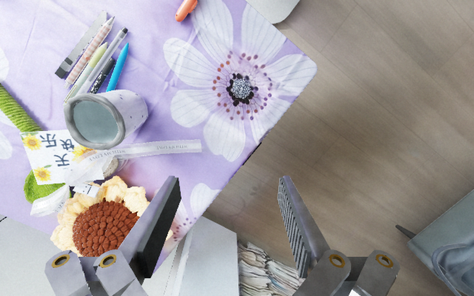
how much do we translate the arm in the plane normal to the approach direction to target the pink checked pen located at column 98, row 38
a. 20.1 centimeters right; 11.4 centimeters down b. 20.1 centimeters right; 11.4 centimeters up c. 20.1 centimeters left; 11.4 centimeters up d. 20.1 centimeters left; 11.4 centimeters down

c. 20.1 centimeters left; 11.4 centimeters up

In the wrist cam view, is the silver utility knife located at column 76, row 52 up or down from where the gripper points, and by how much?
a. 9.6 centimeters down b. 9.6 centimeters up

b. 9.6 centimeters up

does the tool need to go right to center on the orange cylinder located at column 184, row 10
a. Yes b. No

b. No

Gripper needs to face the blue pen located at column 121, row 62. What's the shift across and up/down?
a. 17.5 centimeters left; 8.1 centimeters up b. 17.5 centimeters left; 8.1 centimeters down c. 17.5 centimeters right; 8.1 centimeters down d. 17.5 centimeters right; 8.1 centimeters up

a. 17.5 centimeters left; 8.1 centimeters up

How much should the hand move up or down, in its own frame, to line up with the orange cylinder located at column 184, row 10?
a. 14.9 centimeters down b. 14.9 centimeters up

b. 14.9 centimeters up

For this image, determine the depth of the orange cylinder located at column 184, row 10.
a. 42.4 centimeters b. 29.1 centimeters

b. 29.1 centimeters

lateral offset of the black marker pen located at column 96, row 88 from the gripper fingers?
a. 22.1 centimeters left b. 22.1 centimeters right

a. 22.1 centimeters left

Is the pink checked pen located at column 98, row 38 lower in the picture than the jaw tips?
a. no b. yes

a. no

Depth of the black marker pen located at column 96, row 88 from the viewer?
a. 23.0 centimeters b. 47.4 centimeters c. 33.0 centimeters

c. 33.0 centimeters

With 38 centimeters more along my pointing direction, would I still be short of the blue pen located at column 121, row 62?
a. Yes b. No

b. No

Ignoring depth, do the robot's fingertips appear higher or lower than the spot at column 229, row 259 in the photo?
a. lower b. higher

b. higher

